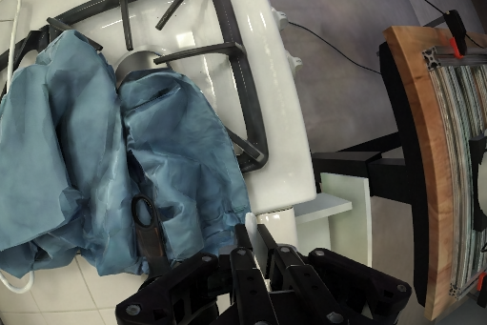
The TCP reaches the stove grate at (230, 25) after a tool-frame translation of 0.4 cm to the left, 19.0 cm up and 11.5 cm forward.
Only counting the approach direction, the blue cloth at (59, 202) is forward of the fingertip plane by 1.6 cm.
Aligning the claw with the blue cloth at (59, 202) in the gripper's own frame takes 15.1 cm to the left and 2.1 cm up.
